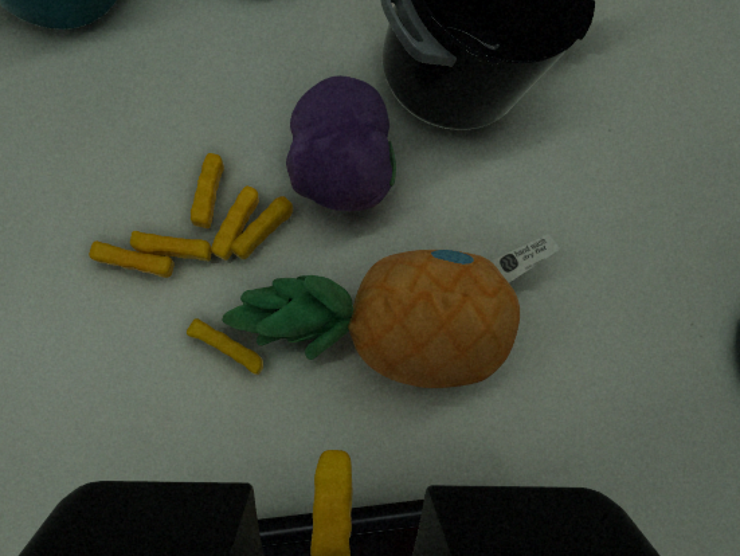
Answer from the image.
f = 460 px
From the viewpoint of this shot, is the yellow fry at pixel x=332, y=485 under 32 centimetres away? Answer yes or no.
yes

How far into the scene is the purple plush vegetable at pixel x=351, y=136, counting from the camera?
Roughly 28 centimetres.

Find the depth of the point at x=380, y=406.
Depth: 30 centimetres.

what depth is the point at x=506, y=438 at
Depth: 31 centimetres.

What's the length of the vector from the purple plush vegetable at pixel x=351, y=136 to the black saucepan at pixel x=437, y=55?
~6 centimetres

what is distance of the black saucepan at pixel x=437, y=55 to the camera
28 centimetres or so.

